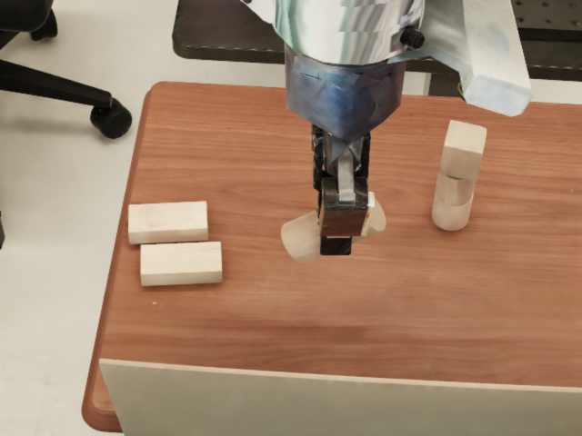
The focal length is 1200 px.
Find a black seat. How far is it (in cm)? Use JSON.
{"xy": [102, 112], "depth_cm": 200.6}
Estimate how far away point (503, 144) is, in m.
1.000
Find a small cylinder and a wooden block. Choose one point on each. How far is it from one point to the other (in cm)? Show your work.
Small cylinder: pixel (456, 214), depth ≈ 92.1 cm
Wooden block: pixel (155, 269), depth ≈ 88.4 cm
Difference across the image ≈ 23.0 cm
Depth difference = 92.1 - 88.4 = 3.7 cm
Distance = √(difference across the image² + depth difference²) = √(23.0² + 3.7²) = 23.3 cm
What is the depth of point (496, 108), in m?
0.672
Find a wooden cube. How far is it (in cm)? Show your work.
Location: (452, 163)
Edges: (457, 177), (468, 123)
Apparent size = √((468 - 457)² + (177 - 123)²) = 55 px
Real size ≈ 4.1 cm
Distance from the camera = focal length · real size / apparent size = 1200 · 4.1 / 55 = 89.5 cm
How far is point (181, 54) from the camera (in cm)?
113.7
